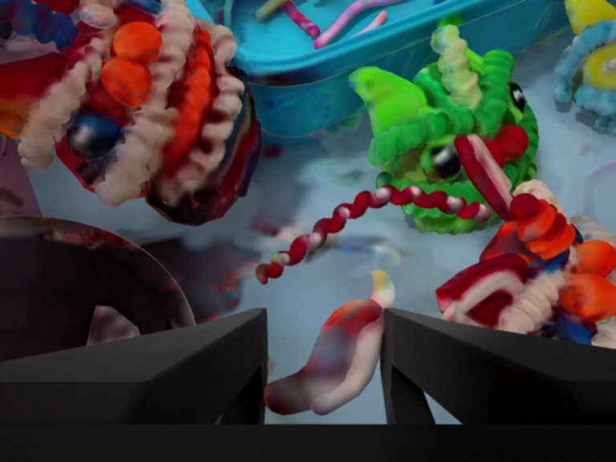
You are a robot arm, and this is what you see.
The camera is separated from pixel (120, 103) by seven inches.
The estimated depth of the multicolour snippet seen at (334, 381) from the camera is four inches.
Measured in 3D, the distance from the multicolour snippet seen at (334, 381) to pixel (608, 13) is ten inches.
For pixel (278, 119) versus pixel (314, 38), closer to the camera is pixel (278, 119).
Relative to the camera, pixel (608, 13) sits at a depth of eleven inches.
